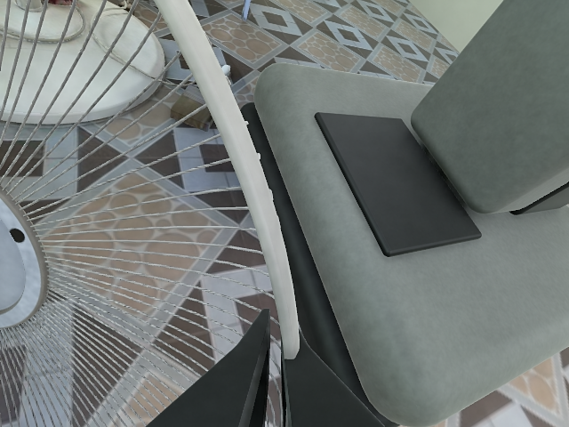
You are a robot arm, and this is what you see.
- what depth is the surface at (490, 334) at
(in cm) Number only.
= 27.2
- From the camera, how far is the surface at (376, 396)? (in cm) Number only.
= 25.4
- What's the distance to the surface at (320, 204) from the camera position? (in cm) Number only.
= 31.7
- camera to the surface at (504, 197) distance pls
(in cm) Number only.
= 30.5
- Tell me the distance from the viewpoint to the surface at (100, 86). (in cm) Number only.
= 50.1
